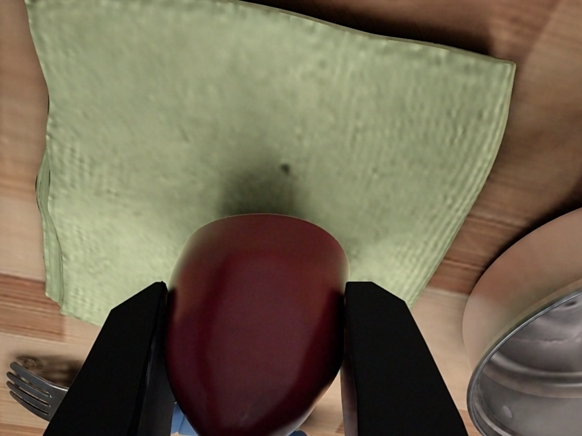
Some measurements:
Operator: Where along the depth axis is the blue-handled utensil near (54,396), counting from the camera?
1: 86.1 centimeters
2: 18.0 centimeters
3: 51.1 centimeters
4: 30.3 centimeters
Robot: 2: 18.0 centimeters
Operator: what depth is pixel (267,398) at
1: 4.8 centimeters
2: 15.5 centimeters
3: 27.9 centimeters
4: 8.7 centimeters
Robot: 4: 8.7 centimeters
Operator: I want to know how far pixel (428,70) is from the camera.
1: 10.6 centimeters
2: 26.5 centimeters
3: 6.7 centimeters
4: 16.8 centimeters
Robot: 1: 10.6 centimeters
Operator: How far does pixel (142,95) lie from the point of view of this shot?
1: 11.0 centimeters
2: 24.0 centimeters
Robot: 1: 11.0 centimeters
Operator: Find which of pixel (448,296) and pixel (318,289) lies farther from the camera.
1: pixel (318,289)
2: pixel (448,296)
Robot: 2: pixel (448,296)
